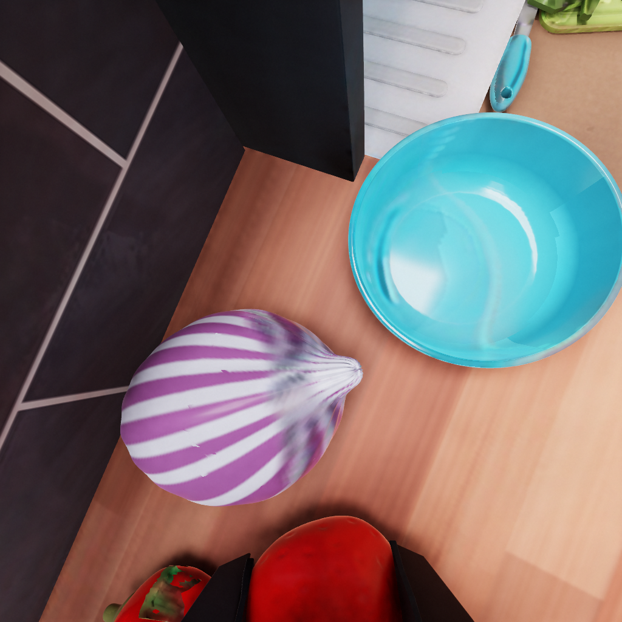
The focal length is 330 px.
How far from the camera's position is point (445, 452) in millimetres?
109

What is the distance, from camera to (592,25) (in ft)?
0.69

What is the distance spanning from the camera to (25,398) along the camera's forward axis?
0.275 ft

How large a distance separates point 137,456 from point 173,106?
3.73 inches

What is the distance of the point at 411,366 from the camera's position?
114mm

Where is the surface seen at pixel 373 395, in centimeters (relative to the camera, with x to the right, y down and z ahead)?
(2.2, 3.0, 11.5)

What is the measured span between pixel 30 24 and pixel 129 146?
0.093 ft

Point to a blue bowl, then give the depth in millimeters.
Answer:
(474, 279), 112 millimeters

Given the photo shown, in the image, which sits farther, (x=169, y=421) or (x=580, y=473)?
(x=580, y=473)

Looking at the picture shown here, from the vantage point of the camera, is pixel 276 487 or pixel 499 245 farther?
pixel 499 245

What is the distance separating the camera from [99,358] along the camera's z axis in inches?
4.03

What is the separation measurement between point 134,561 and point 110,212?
126 millimetres

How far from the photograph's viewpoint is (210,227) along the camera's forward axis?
0.431ft

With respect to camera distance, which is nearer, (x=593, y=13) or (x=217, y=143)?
(x=217, y=143)

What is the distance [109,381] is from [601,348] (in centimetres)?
16.3

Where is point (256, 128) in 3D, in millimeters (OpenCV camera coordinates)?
(-19, -65, 116)

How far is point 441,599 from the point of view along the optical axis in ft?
0.25

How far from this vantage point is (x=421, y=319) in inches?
4.44
